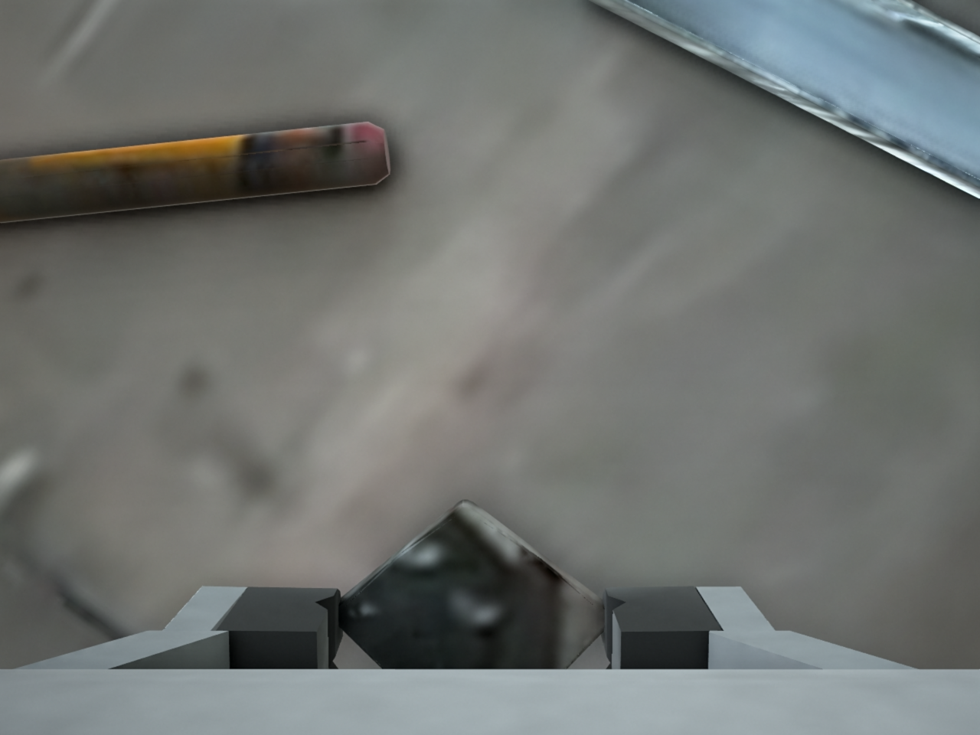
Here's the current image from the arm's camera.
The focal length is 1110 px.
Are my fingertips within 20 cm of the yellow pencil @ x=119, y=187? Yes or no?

yes

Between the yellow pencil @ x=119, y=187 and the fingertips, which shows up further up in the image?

the yellow pencil @ x=119, y=187

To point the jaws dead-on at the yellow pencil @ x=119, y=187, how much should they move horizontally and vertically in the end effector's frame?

4.7 cm left; 5.2 cm up

